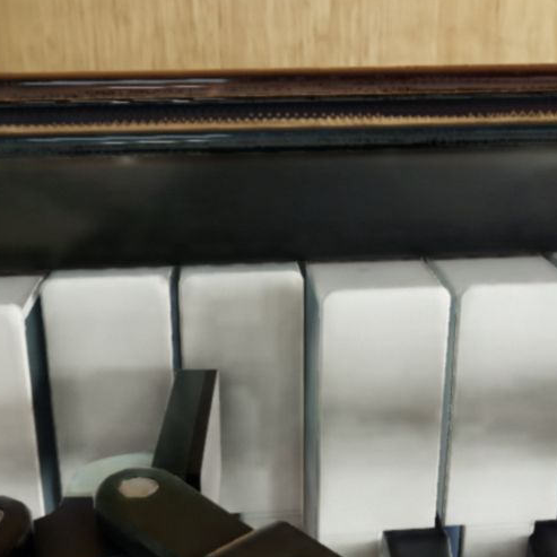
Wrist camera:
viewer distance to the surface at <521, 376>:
15.4 centimeters.
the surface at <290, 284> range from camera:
15.5 centimeters.
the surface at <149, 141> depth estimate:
15.6 centimeters.
